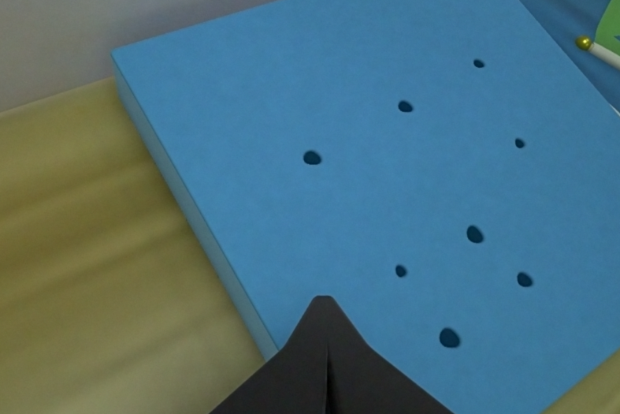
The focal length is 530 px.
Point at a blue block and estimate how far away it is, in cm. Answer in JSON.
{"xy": [417, 76], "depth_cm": 23.4}
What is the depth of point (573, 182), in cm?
22.7
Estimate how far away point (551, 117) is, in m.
0.24
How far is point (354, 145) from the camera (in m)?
0.21
